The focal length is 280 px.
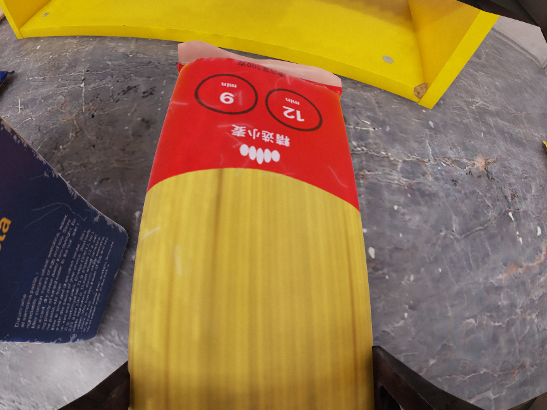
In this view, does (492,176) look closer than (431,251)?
No

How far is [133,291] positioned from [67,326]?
0.233ft

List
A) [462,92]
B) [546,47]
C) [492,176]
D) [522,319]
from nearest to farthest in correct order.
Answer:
[522,319], [492,176], [462,92], [546,47]

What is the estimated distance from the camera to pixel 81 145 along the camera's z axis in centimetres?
18.1

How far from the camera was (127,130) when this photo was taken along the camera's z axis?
189 millimetres

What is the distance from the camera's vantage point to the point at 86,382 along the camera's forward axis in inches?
4.88

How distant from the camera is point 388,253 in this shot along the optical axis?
172 millimetres

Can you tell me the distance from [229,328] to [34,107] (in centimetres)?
27.6

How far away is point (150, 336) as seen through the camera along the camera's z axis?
0.228ft

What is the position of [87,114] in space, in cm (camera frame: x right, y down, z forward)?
(-15.5, -7.4, 19.2)

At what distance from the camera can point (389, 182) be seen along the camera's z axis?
191 mm

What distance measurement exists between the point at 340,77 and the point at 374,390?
231 millimetres

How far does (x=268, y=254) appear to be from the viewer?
0.088 m

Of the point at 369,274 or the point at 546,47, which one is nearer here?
the point at 369,274

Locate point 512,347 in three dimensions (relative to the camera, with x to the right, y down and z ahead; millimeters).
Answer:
(189, 116, 149)

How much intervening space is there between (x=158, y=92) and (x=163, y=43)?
69 millimetres

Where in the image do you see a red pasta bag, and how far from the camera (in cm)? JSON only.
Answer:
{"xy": [211, 314], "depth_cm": 7.5}

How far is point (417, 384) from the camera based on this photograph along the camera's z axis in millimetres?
61
